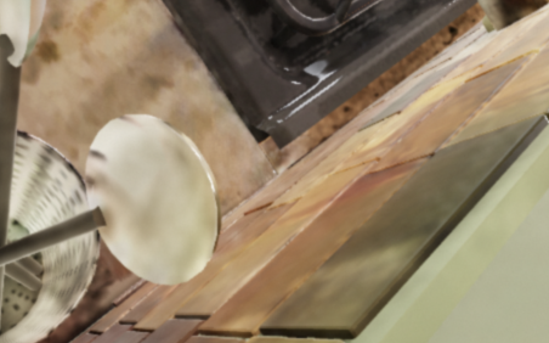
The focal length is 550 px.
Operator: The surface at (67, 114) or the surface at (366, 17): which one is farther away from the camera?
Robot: The surface at (366, 17)
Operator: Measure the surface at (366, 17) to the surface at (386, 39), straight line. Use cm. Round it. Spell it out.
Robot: Four centimetres
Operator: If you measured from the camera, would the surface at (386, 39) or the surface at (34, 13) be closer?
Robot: The surface at (34, 13)
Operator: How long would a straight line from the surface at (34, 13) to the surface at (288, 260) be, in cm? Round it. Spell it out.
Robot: Twelve centimetres
